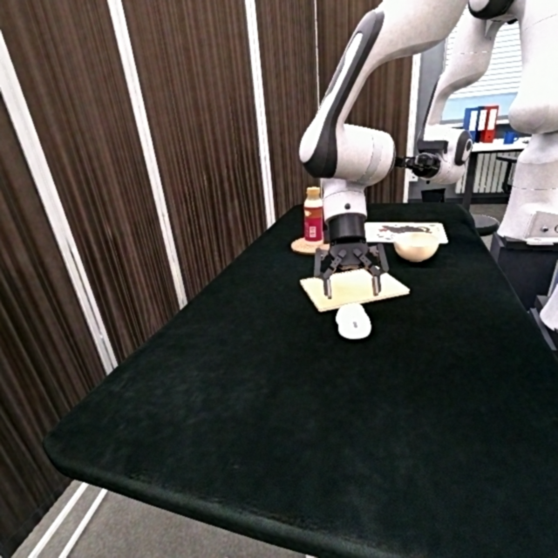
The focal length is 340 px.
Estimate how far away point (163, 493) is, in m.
0.40
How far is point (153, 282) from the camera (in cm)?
148.3
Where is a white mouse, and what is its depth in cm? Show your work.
Position in the image: (355, 325)
Endpoints: (338, 325), (368, 317)
Apparent size = √((368 − 338)² + (325 − 317)²) = 31 px
Physical size ≈ 6.0 cm
Distance from the camera = focal length × physical size / apparent size = 340 × 6.0 / 31 = 65.8 cm
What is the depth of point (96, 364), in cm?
113.5
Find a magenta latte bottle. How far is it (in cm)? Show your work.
Position in the image: (310, 226)
Endpoints: (313, 194), (313, 245)
Apparent size = 245 − 194 = 51 px
Physical size ≈ 15.6 cm
Distance from the camera = focal length × physical size / apparent size = 340 × 15.6 / 51 = 104.0 cm
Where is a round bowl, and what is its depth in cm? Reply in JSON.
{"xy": [426, 246], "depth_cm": 87.4}
